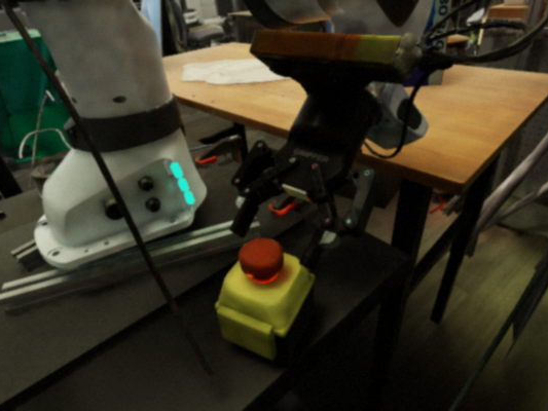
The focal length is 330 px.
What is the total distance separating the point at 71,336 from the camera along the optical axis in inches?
13.88

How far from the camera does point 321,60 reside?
259 millimetres

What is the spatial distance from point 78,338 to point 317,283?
268mm

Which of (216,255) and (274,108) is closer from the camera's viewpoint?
(216,255)

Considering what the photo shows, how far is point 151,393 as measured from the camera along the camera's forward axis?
30.9 cm

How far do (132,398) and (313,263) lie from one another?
209 mm

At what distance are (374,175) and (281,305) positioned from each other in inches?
5.64

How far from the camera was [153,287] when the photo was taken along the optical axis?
401 millimetres

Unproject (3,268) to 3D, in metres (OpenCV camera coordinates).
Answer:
(-0.366, 0.086, 0.451)

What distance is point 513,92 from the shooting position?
0.663 meters

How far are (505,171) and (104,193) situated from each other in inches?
63.23

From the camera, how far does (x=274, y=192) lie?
0.351 m

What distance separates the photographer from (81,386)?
319 millimetres

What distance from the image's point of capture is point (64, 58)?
1.075ft

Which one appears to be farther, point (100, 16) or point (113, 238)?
point (113, 238)

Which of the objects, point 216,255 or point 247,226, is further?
point 216,255

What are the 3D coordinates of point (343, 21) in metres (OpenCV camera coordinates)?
(0.069, -0.181, 0.323)
